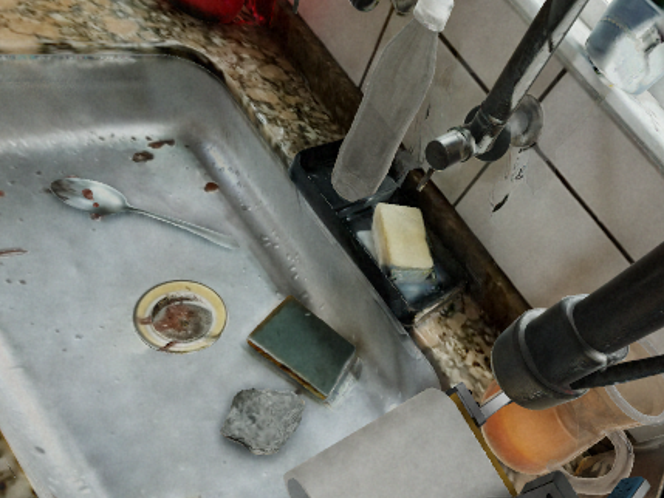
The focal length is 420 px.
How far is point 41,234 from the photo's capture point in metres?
0.538

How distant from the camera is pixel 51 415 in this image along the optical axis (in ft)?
1.428

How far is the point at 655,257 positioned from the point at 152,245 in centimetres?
54.4

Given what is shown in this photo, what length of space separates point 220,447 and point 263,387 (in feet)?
0.248

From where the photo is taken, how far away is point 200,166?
2.141 feet

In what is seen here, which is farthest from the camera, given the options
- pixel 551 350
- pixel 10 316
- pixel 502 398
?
pixel 10 316

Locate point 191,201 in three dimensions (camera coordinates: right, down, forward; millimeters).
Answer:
(-169, -56, 617)

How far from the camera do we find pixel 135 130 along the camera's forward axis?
25.31 inches

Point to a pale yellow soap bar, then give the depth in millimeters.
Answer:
(400, 229), 474 millimeters

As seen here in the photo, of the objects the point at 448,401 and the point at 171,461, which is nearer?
the point at 448,401

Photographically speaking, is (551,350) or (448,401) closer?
(551,350)

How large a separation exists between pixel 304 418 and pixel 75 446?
0.668 ft

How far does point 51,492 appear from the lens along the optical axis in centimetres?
38.0

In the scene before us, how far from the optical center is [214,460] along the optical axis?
44.3 centimetres

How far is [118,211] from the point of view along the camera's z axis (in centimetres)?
57.3

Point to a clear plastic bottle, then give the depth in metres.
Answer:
(367, 156), 0.458 metres

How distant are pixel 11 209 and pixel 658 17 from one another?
2.093 feet

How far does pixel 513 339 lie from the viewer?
0.187 meters

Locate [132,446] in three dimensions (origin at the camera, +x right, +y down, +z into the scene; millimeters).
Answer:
(-179, 191, 436)
